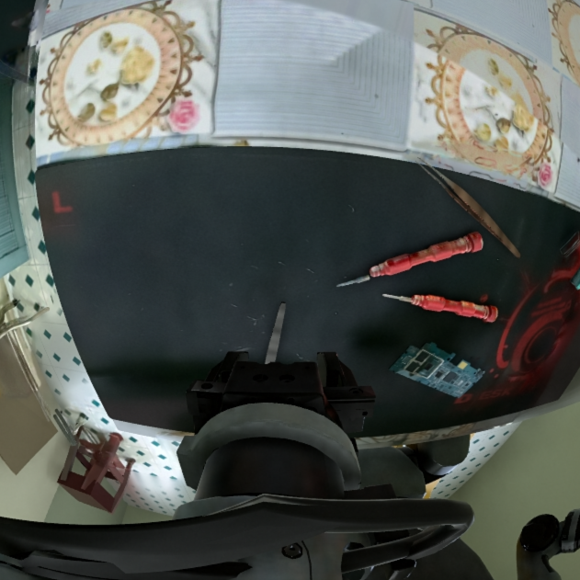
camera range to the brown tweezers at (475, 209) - 7.3 inches.
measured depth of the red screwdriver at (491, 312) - 8.7 inches.
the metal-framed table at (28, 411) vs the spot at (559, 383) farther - The metal-framed table at (28, 411).
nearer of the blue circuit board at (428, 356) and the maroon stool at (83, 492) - The blue circuit board.
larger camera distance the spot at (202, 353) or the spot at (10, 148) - The spot at (10, 148).
